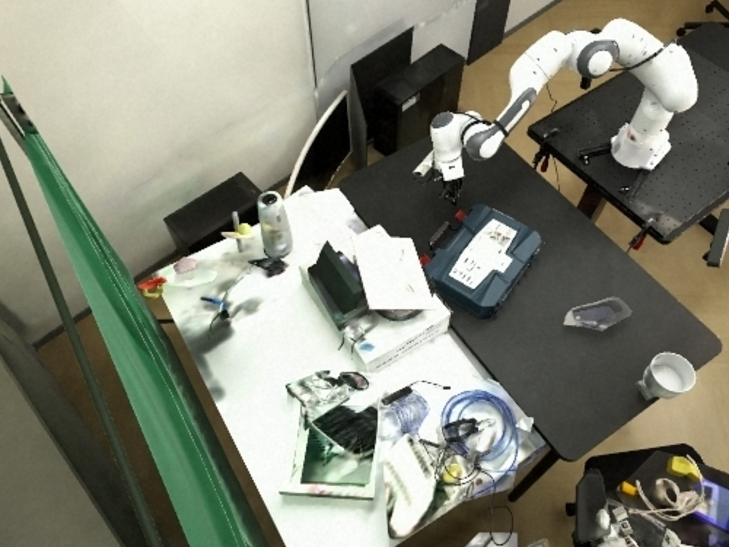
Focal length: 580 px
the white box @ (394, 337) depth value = 178 centimeters
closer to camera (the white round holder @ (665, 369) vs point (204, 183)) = The white round holder @ (665, 369)
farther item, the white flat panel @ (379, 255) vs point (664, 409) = Point (664, 409)
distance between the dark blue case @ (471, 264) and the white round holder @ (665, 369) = 66 centimeters
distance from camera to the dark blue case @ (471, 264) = 192 centimeters
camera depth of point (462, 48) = 363 centimeters
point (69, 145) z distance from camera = 217 centimeters
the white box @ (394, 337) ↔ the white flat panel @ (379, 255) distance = 26 centimeters
